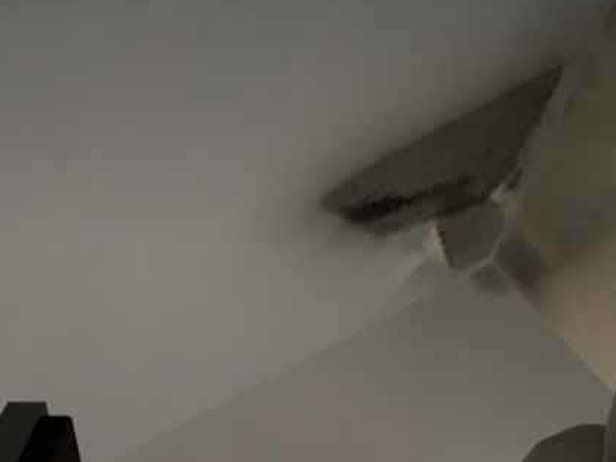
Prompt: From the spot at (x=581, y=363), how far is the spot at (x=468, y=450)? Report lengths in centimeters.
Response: Approx. 17.9 centimeters.

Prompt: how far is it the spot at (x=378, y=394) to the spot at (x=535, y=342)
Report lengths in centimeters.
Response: Approx. 19.5 centimeters.

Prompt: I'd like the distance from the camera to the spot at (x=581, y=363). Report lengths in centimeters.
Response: Approx. 104.6 centimeters.

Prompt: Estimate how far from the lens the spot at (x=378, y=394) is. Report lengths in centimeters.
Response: Approx. 99.5 centimeters.

